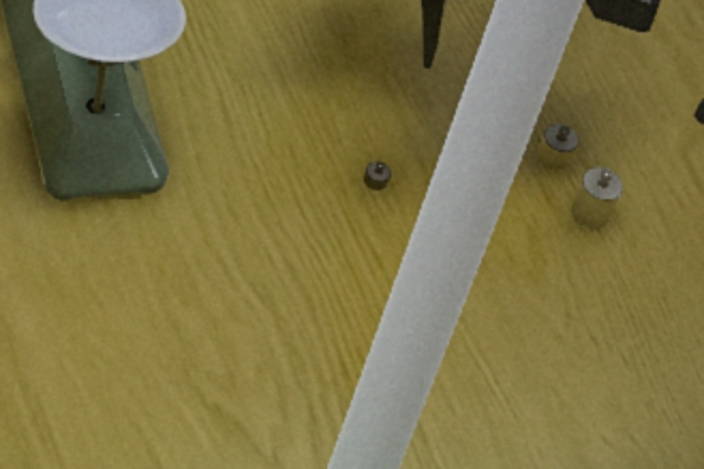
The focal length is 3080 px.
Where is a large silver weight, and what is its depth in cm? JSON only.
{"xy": [598, 189], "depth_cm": 173.0}
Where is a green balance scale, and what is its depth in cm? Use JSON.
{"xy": [112, 129], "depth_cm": 170.0}
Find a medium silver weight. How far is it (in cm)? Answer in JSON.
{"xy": [555, 153], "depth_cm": 175.9}
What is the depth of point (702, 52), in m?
1.846
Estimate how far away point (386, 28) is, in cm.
181.9
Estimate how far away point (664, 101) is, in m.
1.816
